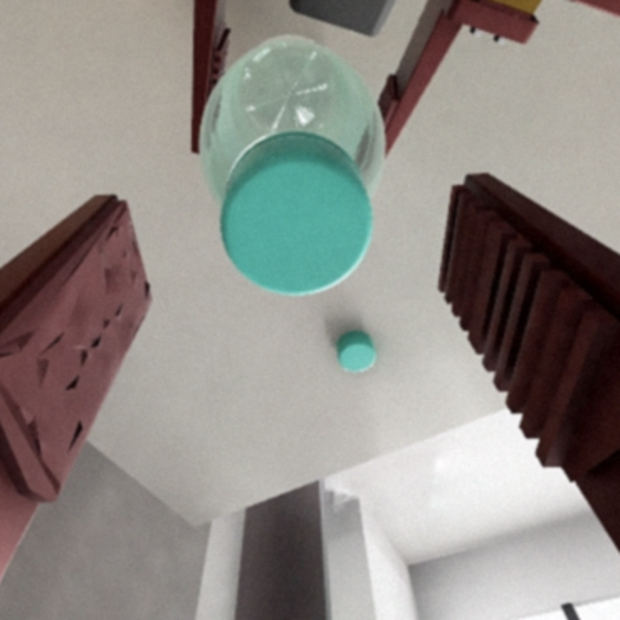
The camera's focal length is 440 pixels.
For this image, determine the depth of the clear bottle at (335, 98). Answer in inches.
Estimated at 4.4 in.
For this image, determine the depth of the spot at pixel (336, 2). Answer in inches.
Estimated at 3.9 in.
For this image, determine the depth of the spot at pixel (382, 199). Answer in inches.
Estimated at 12.4 in.
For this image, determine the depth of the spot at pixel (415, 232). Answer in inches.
Estimated at 13.0 in.
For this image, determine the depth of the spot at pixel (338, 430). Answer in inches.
Estimated at 17.7 in.
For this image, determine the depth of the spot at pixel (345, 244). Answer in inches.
Estimated at 3.6 in.
